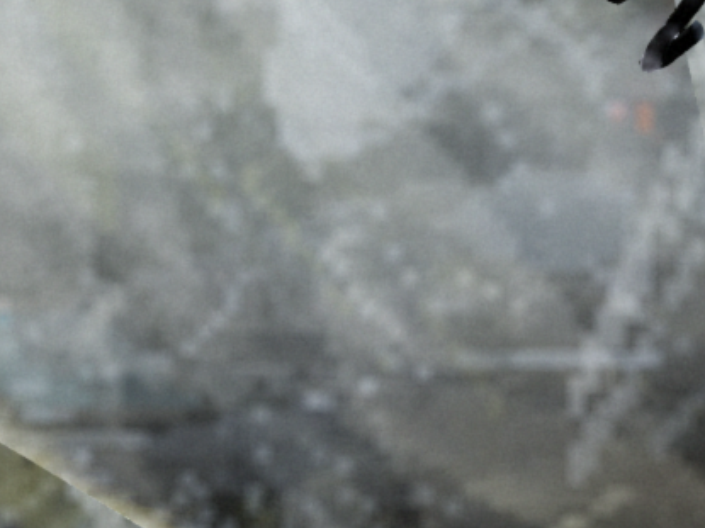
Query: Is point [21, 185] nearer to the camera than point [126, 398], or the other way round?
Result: Point [21, 185]
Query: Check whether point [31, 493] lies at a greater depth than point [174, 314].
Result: Yes
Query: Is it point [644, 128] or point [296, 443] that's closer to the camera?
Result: Point [644, 128]
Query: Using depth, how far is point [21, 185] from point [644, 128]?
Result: 11.0 inches
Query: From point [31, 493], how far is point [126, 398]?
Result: 6.1 inches
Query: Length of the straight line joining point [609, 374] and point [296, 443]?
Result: 8.6 inches
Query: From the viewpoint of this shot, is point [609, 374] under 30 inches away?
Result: Yes
